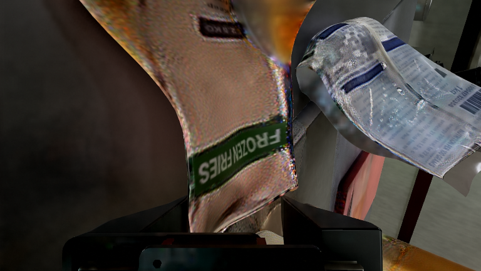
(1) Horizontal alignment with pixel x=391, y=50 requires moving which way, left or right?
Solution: right
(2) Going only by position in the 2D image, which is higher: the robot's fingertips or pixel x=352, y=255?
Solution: the robot's fingertips
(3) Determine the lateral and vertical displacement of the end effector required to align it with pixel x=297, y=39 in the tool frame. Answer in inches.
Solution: right: 2.2 in, up: 5.6 in
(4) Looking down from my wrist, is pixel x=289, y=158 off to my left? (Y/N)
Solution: N
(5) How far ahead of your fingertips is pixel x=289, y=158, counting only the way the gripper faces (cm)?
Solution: 6.8 cm
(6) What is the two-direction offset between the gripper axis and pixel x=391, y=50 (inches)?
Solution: right: 6.4 in, up: 5.6 in
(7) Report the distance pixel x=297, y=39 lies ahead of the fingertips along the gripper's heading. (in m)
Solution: 0.115 m
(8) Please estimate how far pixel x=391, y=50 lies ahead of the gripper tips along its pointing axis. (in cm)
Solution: 15.2 cm
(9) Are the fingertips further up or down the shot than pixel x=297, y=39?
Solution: down
